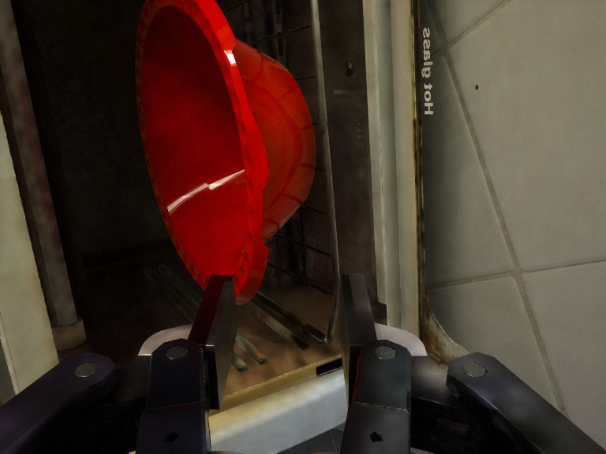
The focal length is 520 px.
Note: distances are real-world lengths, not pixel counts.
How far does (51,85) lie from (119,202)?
3.83 inches

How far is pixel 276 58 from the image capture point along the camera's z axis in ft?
1.020

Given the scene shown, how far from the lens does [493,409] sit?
104mm

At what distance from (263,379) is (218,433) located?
0.031 metres

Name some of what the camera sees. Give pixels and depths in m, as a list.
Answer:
- red bowl [216,197]: 0.296 m

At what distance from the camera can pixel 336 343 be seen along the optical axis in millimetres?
268

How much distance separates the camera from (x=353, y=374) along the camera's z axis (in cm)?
13.1

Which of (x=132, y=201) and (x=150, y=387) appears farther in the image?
(x=132, y=201)

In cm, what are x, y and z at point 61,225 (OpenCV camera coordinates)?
(-13.7, -0.1, 29.5)

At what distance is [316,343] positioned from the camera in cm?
27.0

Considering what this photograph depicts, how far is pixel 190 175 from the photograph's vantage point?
0.979ft

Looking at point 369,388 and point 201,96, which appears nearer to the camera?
point 369,388

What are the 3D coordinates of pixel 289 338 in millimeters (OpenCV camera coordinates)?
(-7, 59, 274)

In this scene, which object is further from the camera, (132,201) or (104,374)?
(132,201)

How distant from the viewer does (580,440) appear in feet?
0.313

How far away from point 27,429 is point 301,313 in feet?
0.707

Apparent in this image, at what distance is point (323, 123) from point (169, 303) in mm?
180

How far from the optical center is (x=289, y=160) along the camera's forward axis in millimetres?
215
